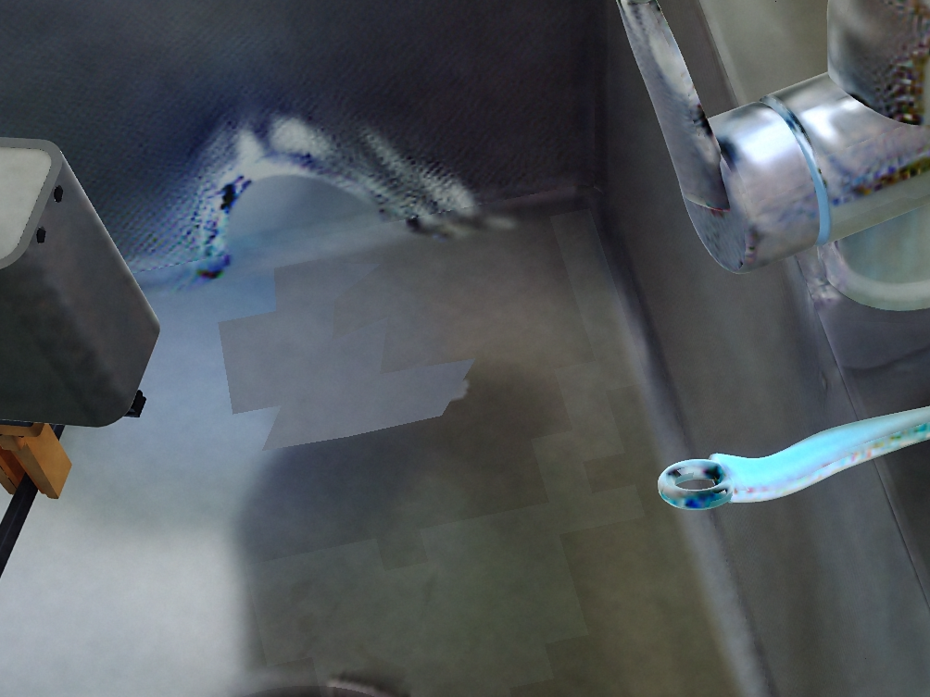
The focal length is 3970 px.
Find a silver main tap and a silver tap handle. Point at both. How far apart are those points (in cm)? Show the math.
Silver main tap: at (911, 195), depth ≈ 116.8 cm
Silver tap handle: at (754, 166), depth ≈ 114.2 cm
Offset across the image ≈ 4.8 cm
Depth offset = 116.8 - 114.2 = 2.6 cm
Distance = √(offset across the image² + depth offset²) = √(4.8² + 2.6²) = 5.5 cm
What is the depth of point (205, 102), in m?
1.48
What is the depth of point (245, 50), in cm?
147.1
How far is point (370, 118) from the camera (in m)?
1.50
